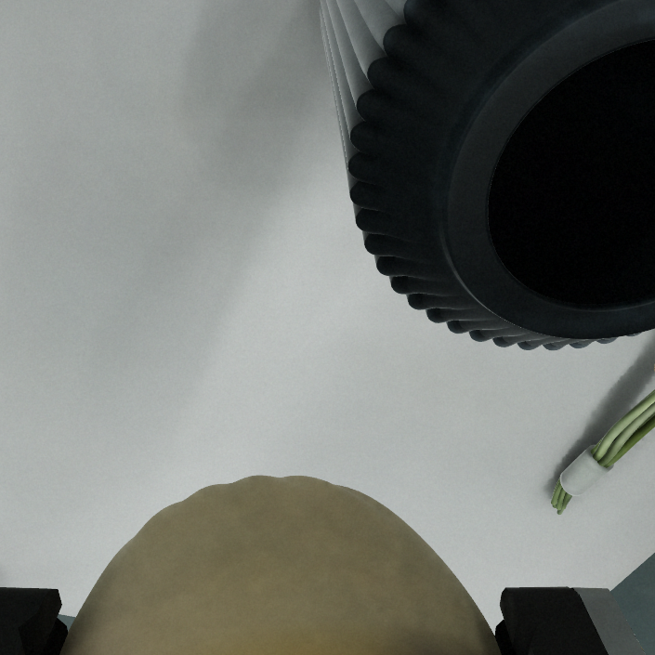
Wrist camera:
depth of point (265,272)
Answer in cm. 34.3
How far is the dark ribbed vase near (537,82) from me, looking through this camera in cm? 9.1
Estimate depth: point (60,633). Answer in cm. 9.4
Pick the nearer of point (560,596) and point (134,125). point (560,596)
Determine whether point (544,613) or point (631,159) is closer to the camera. point (544,613)
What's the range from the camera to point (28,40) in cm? 26.0
